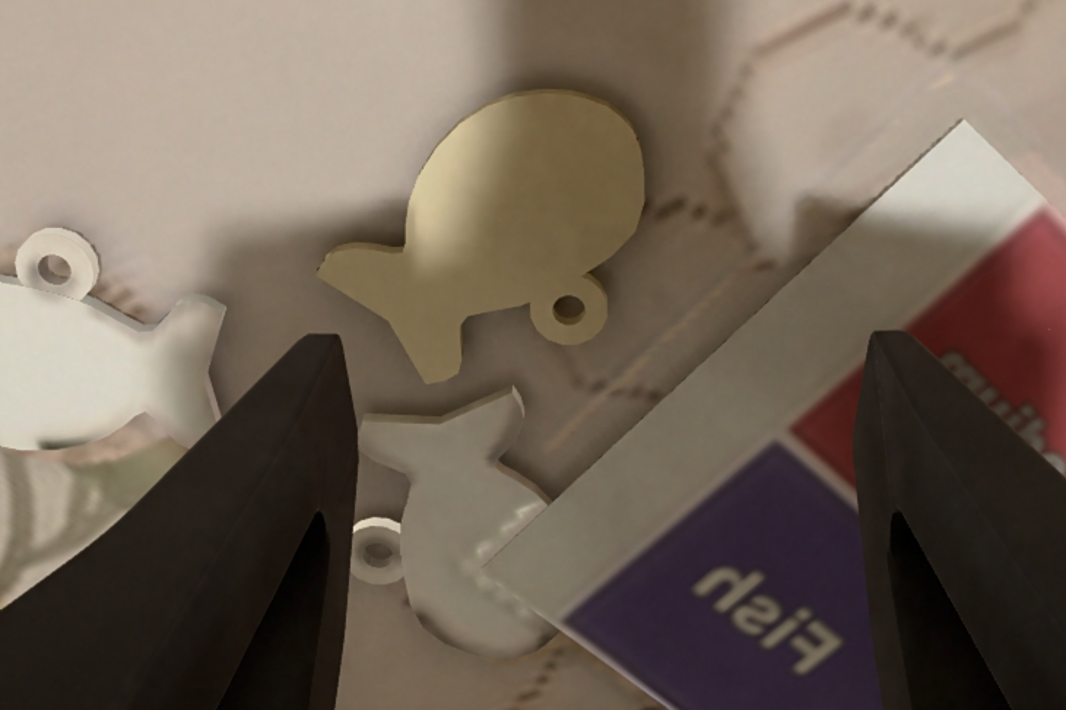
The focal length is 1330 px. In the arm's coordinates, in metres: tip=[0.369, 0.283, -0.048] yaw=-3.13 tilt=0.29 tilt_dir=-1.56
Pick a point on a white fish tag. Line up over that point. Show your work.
White fish tag: at (468, 501)
Where the gripper would land: (600, 203)
Gap right in the image ≈ -0.017 m
Gap up in the image ≈ -0.041 m
Image right, in the arm's axes = (cos(yaw), sin(yaw)) = (cos(-3.13), sin(-3.13)) = (-1.000, -0.012)
Image up, in the arm's axes = (-sin(yaw), cos(yaw)) = (0.012, -1.000)
Move = gap right × image right + gap up × image up = -0.017 × (-1.000, -0.012) + (-0.041) × (0.012, -1.000) = (0.017, 0.041) m
New position = tip + move = (0.369, 0.283) + (0.017, 0.041) = (0.386, 0.324) m
Distance to move = √(0.017² + 0.041²) = 0.044 m
Lined up before the move (within 0.02 m)? 0.044 ≥ 0.02, so no
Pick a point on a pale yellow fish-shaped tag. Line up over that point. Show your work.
Pale yellow fish-shaped tag: at (548, 208)
Where the gripper would land: (600, 203)
Gap right in the image ≈ -0.006 m
Gap up in the image ≈ 0.000 m
Image right, in the arm's axes = (cos(yaw), sin(yaw)) = (cos(-3.13), sin(-3.13)) = (-1.000, -0.012)
Image up, in the arm's axes = (-sin(yaw), cos(yaw)) = (0.012, -1.000)
Move = gap right × image right + gap up × image up = -0.006 × (-1.000, -0.012) + 0.000 × (0.012, -1.000) = (0.006, 0.000) m
New position = tip + move = (0.369, 0.283) + (0.006, 0.000) = (0.375, 0.283) m
Distance to move = √(0.006² + 0.000²) = 0.006 m
Lined up before the move (within 0.02 m)? 0.006 < 0.02, so yes
